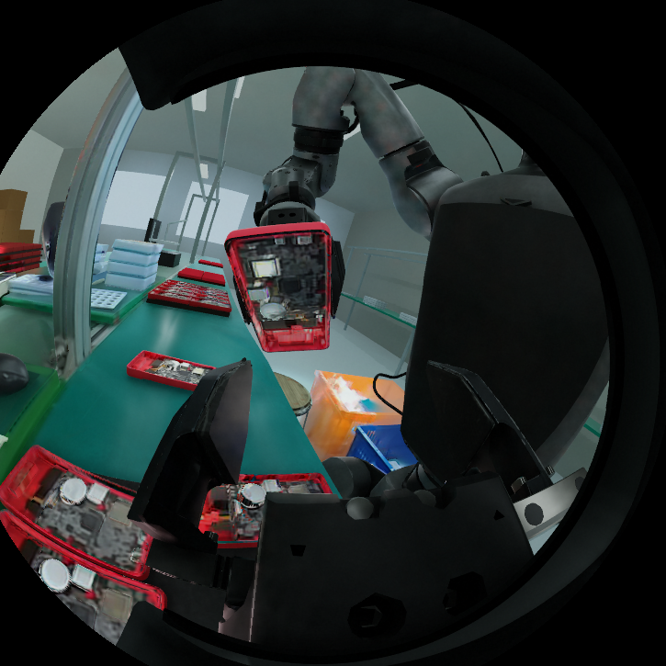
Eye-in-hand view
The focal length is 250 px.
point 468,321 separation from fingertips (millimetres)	111
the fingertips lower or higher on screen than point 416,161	lower
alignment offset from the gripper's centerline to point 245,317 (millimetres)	67 left and 13 down
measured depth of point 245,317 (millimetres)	191
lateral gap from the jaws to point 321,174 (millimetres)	4 left
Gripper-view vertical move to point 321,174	up
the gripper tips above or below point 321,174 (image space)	below
